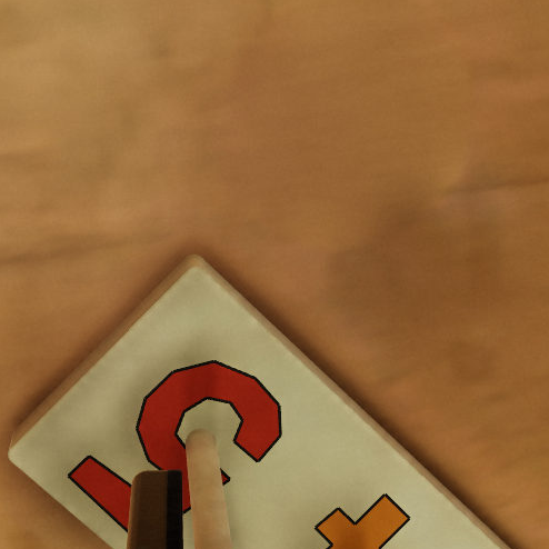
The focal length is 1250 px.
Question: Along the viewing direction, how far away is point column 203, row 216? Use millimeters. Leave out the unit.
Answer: 242

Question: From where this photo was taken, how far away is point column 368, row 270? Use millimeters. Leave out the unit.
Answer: 248

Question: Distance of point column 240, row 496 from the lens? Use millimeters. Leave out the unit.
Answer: 245

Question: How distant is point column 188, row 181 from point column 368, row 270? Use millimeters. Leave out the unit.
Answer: 40

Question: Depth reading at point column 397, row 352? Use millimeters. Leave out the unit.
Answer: 253

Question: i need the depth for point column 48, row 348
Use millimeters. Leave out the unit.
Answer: 246

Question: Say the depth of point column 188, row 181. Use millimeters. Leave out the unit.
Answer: 240

